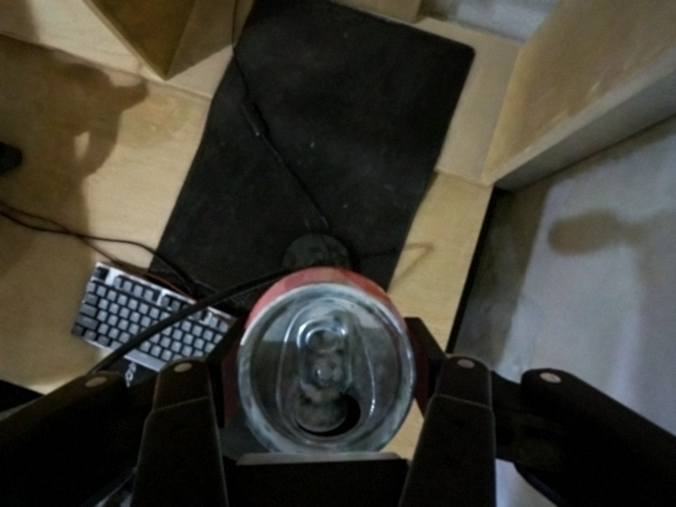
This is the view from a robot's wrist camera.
Looking through the camera, the black desk mat at pixel 378,146 is about 533 mm away.
Relative to the camera, the surface at 465,297 sits at a depth of 1296 mm.
The estimated depth of the black inline cable module at pixel 253,121 from the camera is 528 mm.
